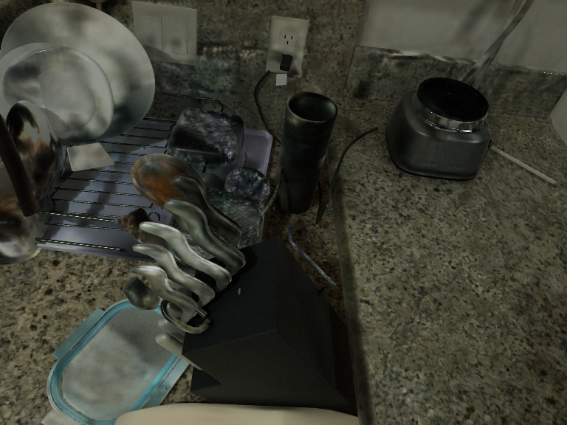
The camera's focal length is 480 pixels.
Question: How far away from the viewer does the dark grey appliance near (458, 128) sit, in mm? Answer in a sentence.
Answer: The dark grey appliance near (458, 128) appears at a camera distance of 798 millimeters.

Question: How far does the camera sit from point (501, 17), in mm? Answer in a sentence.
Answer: From the lens, point (501, 17) is about 901 millimeters away.

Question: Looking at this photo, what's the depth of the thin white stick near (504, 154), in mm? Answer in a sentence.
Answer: The camera sees the thin white stick near (504, 154) at a depth of 925 millimeters.

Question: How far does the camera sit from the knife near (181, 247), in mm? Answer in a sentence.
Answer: The knife near (181, 247) lies at roughly 493 millimeters from the camera.

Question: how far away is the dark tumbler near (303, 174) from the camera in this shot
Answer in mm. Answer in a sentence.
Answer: Looking through the camera, the dark tumbler near (303, 174) is about 825 millimeters away.

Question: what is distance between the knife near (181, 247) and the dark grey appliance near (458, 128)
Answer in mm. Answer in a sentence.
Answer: Measured point to point, the knife near (181, 247) and the dark grey appliance near (458, 128) are 530 millimeters apart.

